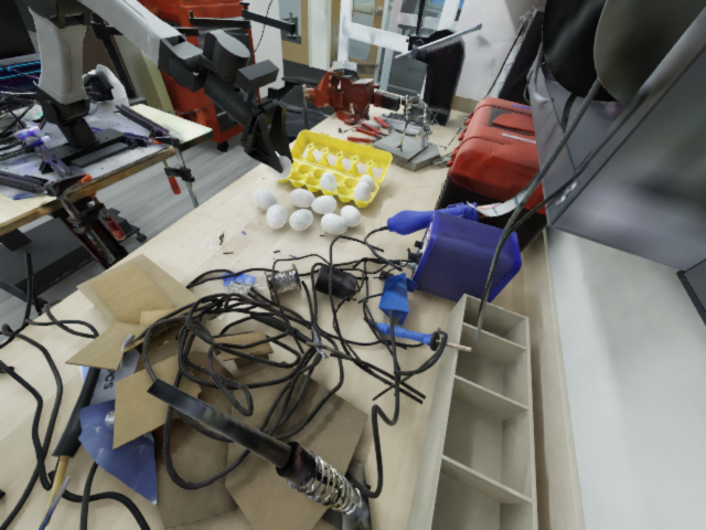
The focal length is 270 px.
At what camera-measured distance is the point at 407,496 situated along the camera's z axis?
32.9 cm

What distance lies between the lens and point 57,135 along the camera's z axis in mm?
799

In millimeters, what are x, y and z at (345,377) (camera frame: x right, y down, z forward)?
(-11, 175, 415)

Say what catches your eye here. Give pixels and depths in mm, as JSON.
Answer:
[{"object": "cardboard scrap", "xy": [104, 345], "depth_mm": 350}, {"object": "soldering iron stand", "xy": [339, 513], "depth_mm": 309}, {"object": "blue soldering iron", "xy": [427, 338], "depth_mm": 407}, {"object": "cardboard sheet", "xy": [131, 288], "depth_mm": 436}, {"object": "yellow egg crate", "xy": [341, 149], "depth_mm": 806}]

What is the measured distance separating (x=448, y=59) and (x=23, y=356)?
139.1 centimetres

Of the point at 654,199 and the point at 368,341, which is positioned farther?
the point at 368,341

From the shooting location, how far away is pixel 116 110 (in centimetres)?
93.1

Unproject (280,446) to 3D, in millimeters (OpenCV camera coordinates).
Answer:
(-62, 157, 230)

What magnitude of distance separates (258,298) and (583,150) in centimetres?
55.7

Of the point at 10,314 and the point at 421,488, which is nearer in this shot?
the point at 421,488

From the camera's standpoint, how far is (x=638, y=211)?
211 mm

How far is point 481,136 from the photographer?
559 mm

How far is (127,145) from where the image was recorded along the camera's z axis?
79.0cm

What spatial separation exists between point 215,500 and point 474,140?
70.1 cm

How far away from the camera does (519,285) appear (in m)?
0.584

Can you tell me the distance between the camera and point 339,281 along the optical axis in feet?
1.580

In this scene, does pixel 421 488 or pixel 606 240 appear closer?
pixel 606 240

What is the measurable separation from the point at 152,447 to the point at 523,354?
0.507 metres
